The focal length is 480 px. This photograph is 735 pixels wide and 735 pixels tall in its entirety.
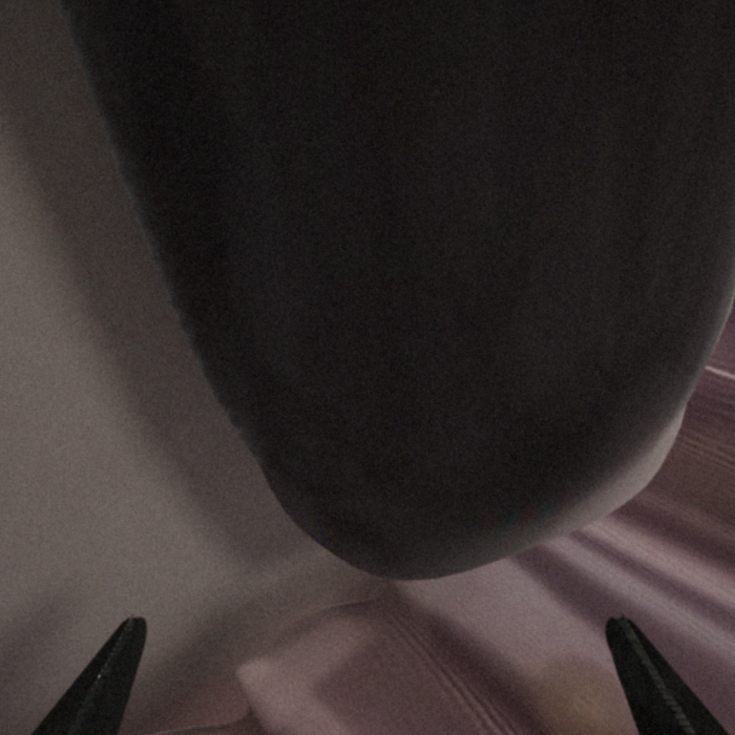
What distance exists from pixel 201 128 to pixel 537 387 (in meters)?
0.083

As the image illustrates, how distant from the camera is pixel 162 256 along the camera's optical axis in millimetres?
120

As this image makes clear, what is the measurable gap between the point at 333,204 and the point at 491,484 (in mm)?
79

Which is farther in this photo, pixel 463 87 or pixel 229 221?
pixel 229 221

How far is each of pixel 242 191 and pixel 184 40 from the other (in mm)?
24

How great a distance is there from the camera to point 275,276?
97 mm

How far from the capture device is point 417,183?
80mm

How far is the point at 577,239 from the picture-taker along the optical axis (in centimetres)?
8.7

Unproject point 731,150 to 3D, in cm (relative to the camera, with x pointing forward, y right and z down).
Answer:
(9.0, 6.7, -4.0)

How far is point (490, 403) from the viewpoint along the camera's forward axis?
10.5 cm

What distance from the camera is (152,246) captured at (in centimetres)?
12.5

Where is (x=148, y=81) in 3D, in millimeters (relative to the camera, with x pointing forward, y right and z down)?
(87, -40, -52)

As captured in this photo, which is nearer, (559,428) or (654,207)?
(654,207)

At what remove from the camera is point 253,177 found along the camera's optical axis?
0.087 metres

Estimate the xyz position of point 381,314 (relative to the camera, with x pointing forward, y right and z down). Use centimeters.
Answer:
(9.5, 0.3, -1.0)

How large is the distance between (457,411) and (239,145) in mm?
69

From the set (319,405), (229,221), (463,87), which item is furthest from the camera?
(319,405)

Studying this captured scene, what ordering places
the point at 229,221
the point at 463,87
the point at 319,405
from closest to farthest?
1. the point at 463,87
2. the point at 229,221
3. the point at 319,405

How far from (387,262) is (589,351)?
4.8cm

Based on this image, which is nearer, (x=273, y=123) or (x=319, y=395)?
(x=273, y=123)

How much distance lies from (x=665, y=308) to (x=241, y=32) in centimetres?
9.5

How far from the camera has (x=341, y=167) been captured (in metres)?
0.080

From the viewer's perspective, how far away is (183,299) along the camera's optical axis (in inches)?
4.88
